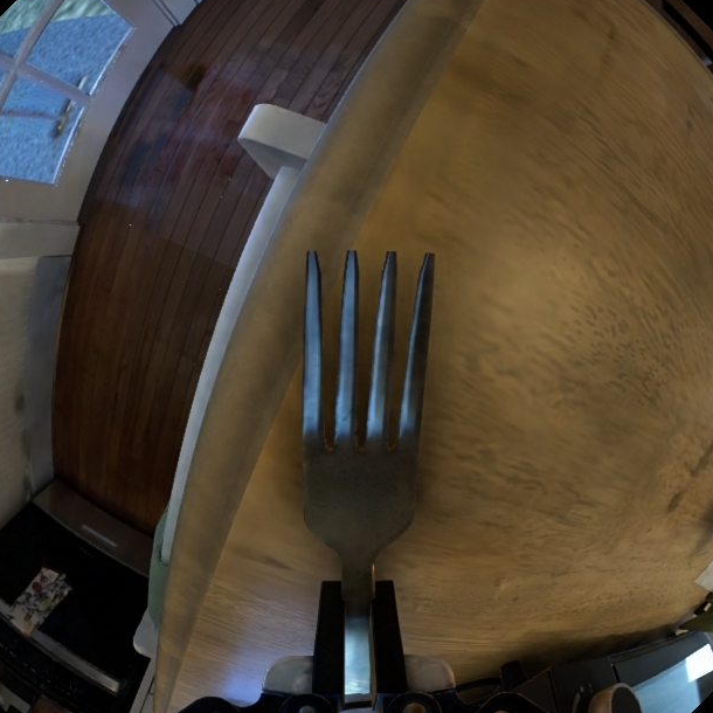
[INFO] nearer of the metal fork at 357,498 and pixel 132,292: the metal fork at 357,498
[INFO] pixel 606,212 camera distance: 0.070 meters
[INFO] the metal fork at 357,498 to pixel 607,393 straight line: 0.080 meters
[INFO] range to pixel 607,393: 0.084 meters
